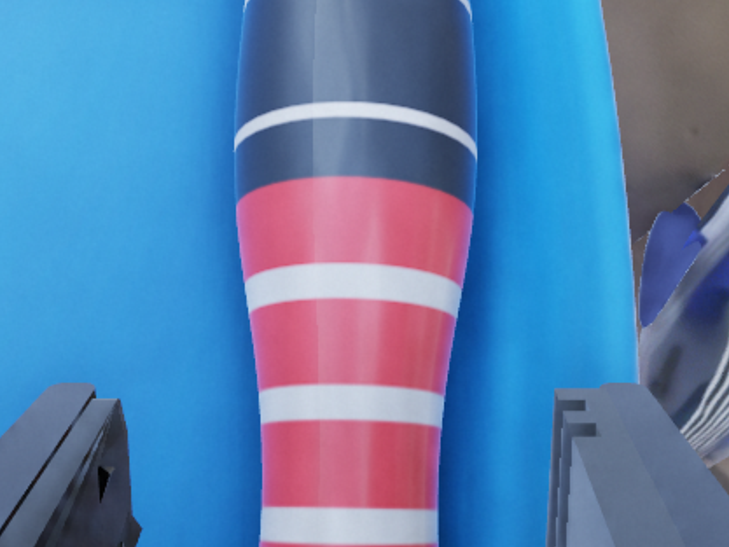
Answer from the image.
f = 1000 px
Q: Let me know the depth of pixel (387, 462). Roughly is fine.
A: About 11 cm.
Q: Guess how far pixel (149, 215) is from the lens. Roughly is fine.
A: Depth: 13 cm.
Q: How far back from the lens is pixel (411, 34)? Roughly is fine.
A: Pixel (411, 34) sits about 11 cm away.
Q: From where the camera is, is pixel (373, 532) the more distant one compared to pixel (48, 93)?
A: no
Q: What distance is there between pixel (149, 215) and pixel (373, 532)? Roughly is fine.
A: 5 cm or so.
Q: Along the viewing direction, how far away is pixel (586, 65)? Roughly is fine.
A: The depth is 13 cm.
